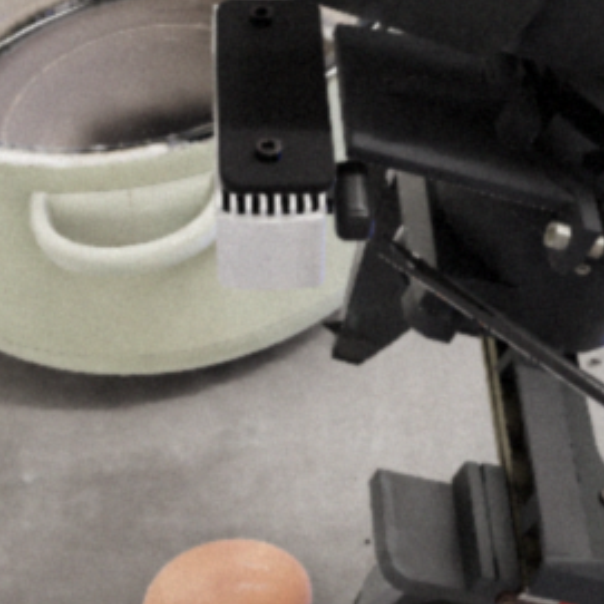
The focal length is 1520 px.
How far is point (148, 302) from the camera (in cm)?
56.2
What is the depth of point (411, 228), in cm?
34.3
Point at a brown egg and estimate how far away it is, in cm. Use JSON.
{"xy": [257, 582], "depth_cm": 50.7}
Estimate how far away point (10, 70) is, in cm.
69.8
